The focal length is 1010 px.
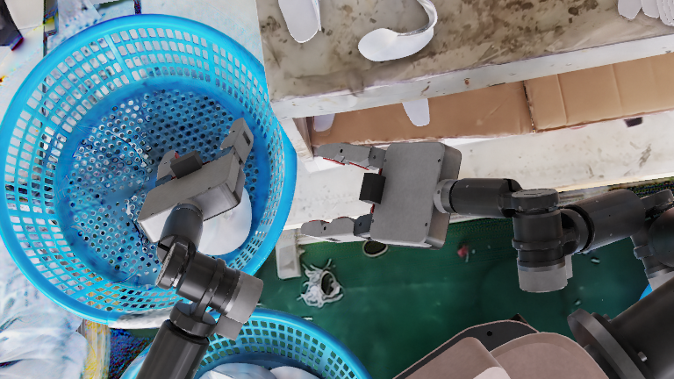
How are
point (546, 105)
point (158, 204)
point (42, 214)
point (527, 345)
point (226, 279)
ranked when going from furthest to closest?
point (42, 214) > point (546, 105) > point (158, 204) > point (226, 279) > point (527, 345)

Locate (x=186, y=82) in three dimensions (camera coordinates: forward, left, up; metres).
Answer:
(1.879, 0.279, 0.199)

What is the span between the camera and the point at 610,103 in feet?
5.529

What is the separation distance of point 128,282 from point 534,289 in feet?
2.696

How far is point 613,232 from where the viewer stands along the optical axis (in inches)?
51.93

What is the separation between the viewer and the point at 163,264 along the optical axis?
1279 millimetres

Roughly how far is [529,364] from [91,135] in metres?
1.093

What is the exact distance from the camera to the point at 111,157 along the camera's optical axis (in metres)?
1.860

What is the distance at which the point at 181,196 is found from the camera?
4.628 feet

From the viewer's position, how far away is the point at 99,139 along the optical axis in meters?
1.873

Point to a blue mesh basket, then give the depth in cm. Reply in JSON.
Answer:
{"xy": [33, 78], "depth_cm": 178.3}

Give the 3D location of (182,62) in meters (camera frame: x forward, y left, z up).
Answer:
(1.849, 0.283, 0.232)

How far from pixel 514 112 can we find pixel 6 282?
1176 mm

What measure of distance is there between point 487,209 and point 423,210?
110mm

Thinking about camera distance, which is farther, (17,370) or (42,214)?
(17,370)

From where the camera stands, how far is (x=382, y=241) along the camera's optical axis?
4.689 feet

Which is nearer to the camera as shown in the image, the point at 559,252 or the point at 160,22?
the point at 559,252

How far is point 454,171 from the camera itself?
4.572 ft
